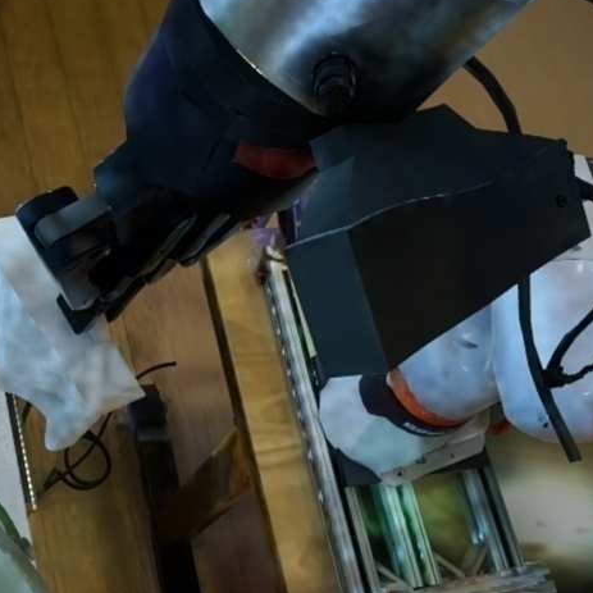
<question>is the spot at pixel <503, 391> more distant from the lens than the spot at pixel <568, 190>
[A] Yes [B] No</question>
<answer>A</answer>
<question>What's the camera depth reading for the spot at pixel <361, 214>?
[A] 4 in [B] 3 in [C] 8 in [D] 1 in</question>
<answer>C</answer>
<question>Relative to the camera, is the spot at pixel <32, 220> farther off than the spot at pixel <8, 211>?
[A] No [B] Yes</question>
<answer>A</answer>
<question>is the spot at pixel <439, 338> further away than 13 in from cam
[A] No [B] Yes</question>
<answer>B</answer>
